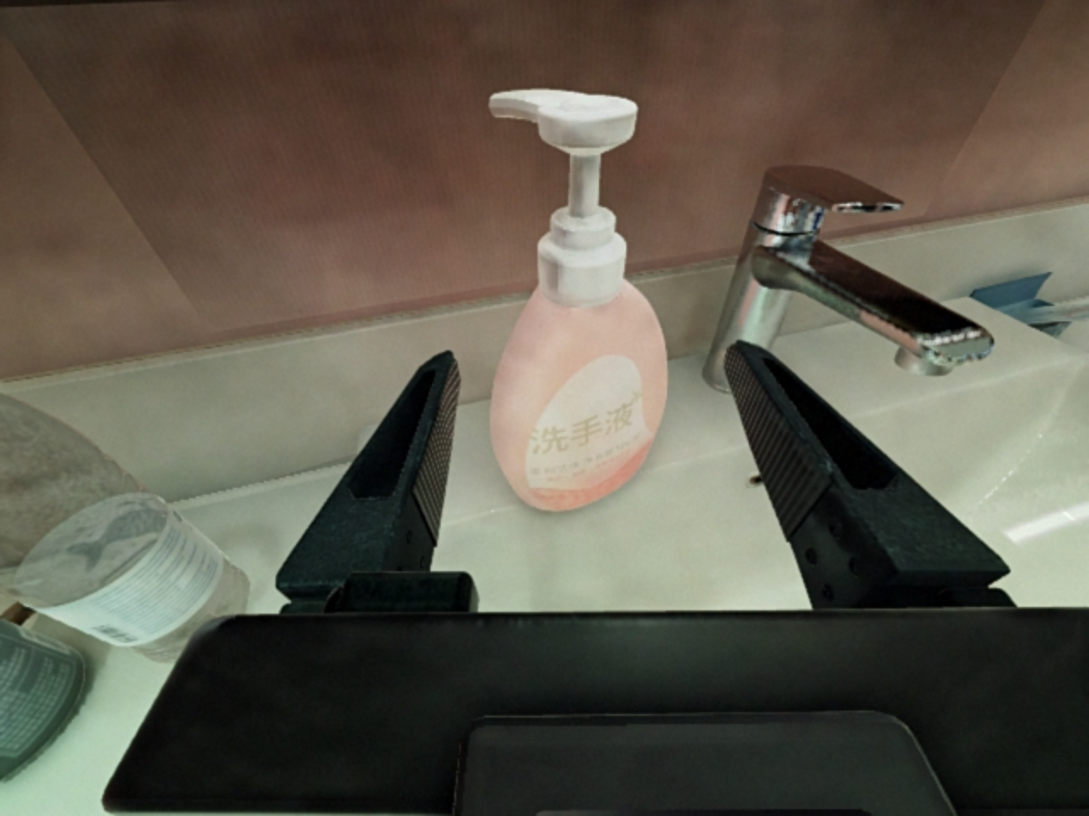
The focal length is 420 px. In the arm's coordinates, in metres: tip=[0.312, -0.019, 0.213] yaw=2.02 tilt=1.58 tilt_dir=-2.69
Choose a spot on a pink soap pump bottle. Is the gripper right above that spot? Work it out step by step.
Pink soap pump bottle: pixel (552, 415)
Going straight down, the gripper lands at: (576, 646)
Error right in the picture ≈ -0.013 m
Error up in the picture ≈ 0.045 m
Picture right, in the arm's axes = (cos(yaw), sin(yaw)) = (cos(2.02), sin(2.02)) = (-0.434, 0.901)
Picture up, in the arm's axes = (-sin(yaw), cos(yaw)) = (-0.901, -0.434)
Move = error right × picture right + error up × picture up = -0.013 × (-0.434, 0.901) + 0.045 × (-0.901, -0.434) = (-0.035, -0.031) m
New position = tip + move = (0.312, -0.019) + (-0.035, -0.031) = (0.277, -0.050) m
Distance to move = √((-0.035)² + (-0.031)²) = 0.047 m
Lined up (within 0.02 m)? 0.047 ≥ 0.02, so no
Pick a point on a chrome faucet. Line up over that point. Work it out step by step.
Chrome faucet: pixel (914, 318)
Going straight down, the gripper lands at: (576, 646)
Error right in the picture ≈ 0.151 m
Error up in the picture ≈ 0.072 m
Picture right, in the arm's axes = (cos(yaw), sin(yaw)) = (cos(2.02), sin(2.02)) = (-0.434, 0.901)
Picture up, in the arm's axes = (-sin(yaw), cos(yaw)) = (-0.901, -0.434)
Move = error right × picture right + error up × picture up = 0.151 × (-0.434, 0.901) + 0.072 × (-0.901, -0.434) = (-0.130, 0.105) m
New position = tip + move = (0.312, -0.019) + (-0.130, 0.105) = (0.182, 0.086) m
Distance to move = √((-0.130)² + 0.105²) = 0.167 m
Lined up to begin with (within 0.02 m)? 0.167 ≥ 0.02, so no
